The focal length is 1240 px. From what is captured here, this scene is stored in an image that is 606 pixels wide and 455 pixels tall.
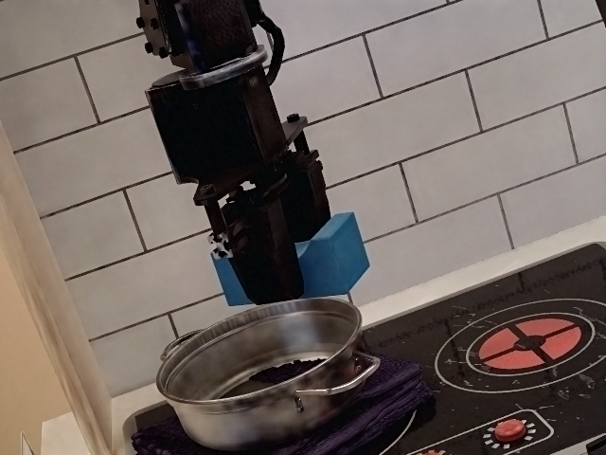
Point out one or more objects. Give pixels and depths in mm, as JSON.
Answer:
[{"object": "silver metal pot", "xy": [211, 414], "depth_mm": 530}]

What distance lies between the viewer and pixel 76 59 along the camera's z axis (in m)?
0.633

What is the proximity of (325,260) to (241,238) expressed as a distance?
0.040m

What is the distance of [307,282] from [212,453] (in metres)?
0.086

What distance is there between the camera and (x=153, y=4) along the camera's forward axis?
0.512m

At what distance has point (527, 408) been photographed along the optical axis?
0.526 m

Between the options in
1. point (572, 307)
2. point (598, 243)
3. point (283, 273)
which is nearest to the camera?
point (283, 273)

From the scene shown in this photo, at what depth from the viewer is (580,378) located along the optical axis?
1.756 ft

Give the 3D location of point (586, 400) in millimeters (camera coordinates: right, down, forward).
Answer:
(119, 72, 517)

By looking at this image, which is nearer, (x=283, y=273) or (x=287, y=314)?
(x=283, y=273)

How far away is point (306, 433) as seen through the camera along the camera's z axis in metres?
0.537

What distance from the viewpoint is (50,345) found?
595 millimetres

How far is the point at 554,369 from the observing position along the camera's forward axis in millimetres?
551

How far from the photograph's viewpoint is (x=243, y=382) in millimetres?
606

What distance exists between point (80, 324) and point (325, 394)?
0.199 metres

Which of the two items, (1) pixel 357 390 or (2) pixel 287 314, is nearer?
(1) pixel 357 390

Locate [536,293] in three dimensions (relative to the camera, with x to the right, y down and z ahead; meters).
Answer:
(0.119, 0.034, 0.632)

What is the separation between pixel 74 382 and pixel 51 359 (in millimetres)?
16
